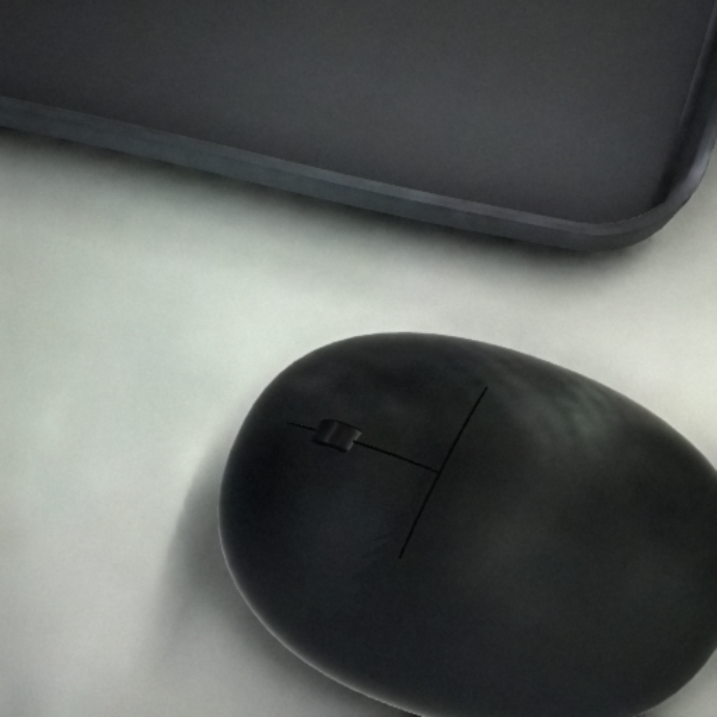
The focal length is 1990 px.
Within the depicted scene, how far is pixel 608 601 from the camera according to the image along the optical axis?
1.512ft

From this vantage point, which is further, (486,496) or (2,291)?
(2,291)

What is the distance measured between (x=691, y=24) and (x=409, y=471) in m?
0.174

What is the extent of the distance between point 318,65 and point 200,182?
0.047 metres

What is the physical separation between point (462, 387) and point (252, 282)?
9.3 centimetres

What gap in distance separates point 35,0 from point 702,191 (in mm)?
200

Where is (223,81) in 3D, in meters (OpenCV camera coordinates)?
(-0.038, -0.078, 0.563)

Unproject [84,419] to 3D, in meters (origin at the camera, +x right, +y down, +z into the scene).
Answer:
(-0.073, 0.016, 0.532)

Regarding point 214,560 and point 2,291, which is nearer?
point 214,560

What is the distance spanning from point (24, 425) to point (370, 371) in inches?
4.23

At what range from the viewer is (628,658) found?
466 millimetres

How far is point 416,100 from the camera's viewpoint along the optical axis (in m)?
0.555

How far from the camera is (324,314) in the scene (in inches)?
21.15

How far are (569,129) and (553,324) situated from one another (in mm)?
57

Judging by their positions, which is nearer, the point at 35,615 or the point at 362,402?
the point at 362,402

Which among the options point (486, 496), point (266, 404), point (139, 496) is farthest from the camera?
point (139, 496)

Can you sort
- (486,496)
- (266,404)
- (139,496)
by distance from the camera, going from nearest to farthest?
(486,496)
(266,404)
(139,496)

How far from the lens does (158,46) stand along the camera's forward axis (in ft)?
1.867

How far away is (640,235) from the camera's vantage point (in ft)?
1.699

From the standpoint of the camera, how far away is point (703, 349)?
52.3cm

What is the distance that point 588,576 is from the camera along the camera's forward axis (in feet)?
1.505

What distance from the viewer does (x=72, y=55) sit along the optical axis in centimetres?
57.1

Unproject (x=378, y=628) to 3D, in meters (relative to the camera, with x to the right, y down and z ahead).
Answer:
(0.005, 0.062, 0.454)
